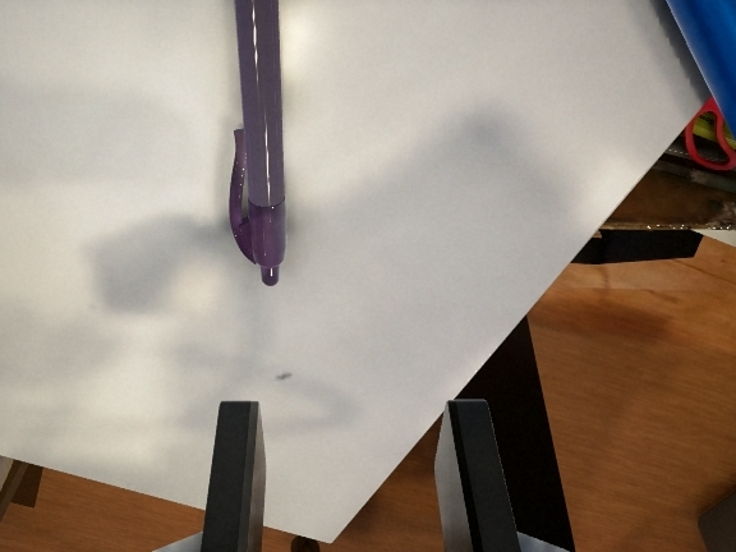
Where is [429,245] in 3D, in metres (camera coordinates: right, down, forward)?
(0.019, -0.009, 0.215)

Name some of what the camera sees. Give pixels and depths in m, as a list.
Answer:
- purple pen (260,225): 0.198 m

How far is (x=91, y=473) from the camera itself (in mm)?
304

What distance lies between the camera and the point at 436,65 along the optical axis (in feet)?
0.583

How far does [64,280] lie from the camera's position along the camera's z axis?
229 mm

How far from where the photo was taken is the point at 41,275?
0.746ft

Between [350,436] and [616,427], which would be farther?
[616,427]

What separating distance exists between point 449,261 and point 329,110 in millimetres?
62

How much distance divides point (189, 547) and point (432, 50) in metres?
0.127

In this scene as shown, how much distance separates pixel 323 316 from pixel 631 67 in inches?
4.66

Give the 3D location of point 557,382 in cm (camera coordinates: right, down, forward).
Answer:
(36.0, 20.3, 136.5)

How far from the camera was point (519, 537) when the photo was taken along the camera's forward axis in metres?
0.106

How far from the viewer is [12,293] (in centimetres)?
23.3

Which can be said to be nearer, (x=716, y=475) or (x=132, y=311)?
(x=132, y=311)

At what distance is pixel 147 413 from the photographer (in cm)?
27.5

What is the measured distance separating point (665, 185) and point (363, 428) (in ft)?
0.976

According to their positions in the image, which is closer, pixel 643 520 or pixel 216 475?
pixel 216 475

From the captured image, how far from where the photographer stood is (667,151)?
0.480 meters
